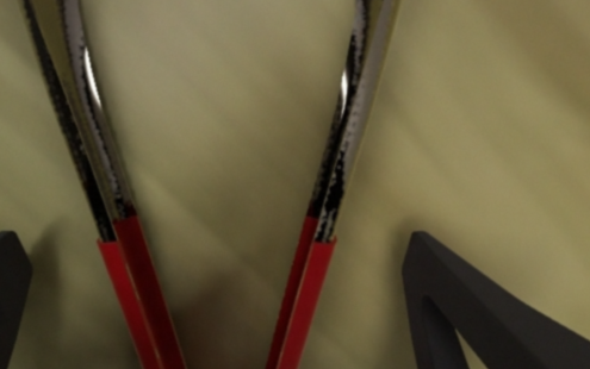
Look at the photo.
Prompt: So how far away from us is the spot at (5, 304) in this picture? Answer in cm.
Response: 9.6 cm

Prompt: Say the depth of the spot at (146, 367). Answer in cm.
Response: 11.2 cm

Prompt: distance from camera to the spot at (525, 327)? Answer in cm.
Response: 6.8 cm

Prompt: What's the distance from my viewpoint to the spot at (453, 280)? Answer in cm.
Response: 8.5 cm

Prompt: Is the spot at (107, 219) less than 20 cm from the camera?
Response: yes

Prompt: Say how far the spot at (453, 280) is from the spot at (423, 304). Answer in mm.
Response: 18 mm

